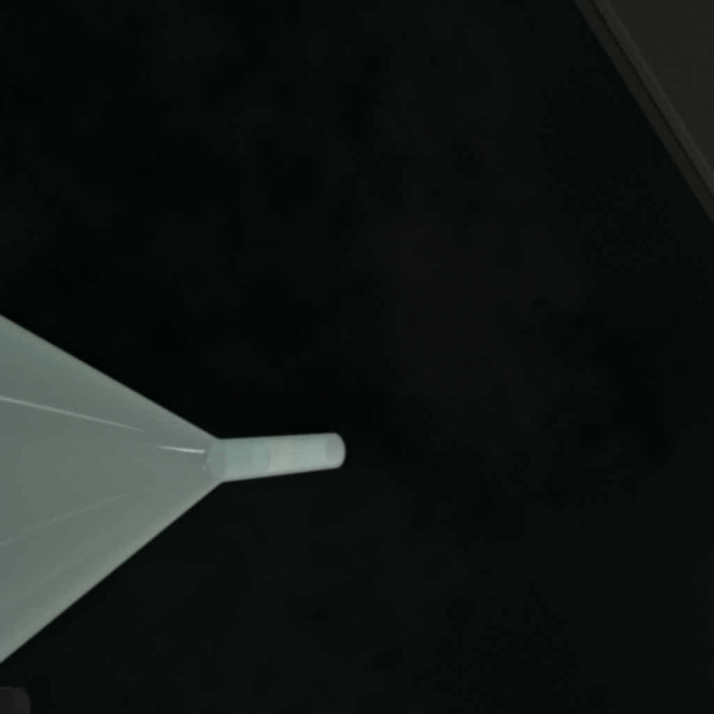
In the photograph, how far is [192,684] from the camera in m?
0.219

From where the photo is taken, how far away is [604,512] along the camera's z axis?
268mm

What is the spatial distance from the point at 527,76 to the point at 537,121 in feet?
0.048

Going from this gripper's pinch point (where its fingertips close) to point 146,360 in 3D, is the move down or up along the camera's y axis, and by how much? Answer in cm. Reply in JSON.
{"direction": "up", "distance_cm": 4.6}

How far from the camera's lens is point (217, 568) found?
219 mm

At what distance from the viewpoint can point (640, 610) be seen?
278mm

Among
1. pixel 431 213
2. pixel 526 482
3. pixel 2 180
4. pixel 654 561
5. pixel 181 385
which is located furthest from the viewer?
pixel 654 561

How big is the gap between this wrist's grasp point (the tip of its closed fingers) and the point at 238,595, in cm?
14.2

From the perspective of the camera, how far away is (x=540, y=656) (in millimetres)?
263

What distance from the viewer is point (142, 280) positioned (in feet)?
0.668

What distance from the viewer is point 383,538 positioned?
0.777 feet

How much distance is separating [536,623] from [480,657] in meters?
0.024

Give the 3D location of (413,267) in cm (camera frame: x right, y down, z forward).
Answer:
(1.8, -2.8, 23.2)

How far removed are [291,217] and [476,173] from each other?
6.3cm

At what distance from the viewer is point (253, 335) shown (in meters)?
0.216

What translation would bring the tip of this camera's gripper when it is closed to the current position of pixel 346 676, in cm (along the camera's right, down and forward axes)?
(-0.4, 5.6, 15.1)

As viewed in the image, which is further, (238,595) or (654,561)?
(654,561)

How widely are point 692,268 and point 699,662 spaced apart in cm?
15.5

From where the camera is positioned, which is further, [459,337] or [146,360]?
[459,337]

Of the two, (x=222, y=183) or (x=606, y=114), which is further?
(x=606, y=114)

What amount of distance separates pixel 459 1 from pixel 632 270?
0.108 m

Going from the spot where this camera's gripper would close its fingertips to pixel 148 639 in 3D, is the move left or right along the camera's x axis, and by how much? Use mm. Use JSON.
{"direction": "left", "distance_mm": 61}

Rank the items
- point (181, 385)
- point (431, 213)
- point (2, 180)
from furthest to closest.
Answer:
point (431, 213) → point (181, 385) → point (2, 180)

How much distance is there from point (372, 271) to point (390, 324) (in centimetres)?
1.7

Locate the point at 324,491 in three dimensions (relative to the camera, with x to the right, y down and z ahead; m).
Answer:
(-0.010, 0.041, 0.228)

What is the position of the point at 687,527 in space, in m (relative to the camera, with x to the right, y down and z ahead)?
(0.126, 0.065, 0.282)

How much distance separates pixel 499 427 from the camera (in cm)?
24.9
